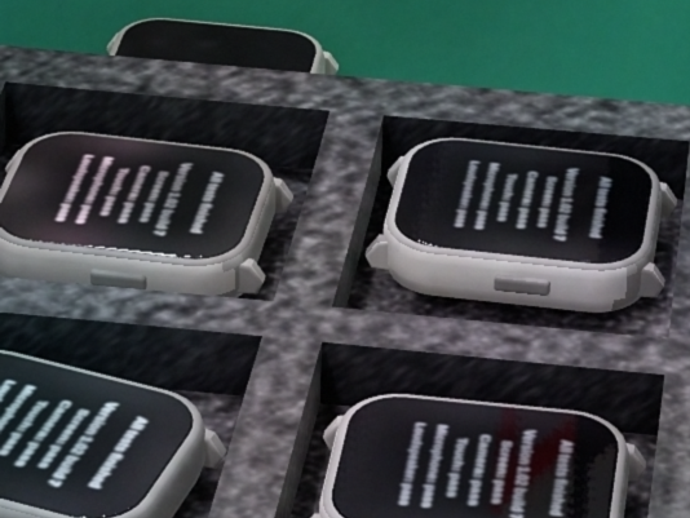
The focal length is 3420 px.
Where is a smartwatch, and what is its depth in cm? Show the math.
Location: (384, 482)
Opposite edges: (324, 481), (623, 511)
Size in pixels = sqrt((623 - 324)^2 + (511 - 481)^2) = 301 px
True size: about 4.8 cm
Depth = focal length * true size / size in pixels = 3420 * 4.8 / 301 = 54.5 cm
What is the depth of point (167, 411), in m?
0.556
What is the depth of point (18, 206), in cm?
60.2
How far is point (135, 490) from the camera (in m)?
0.540
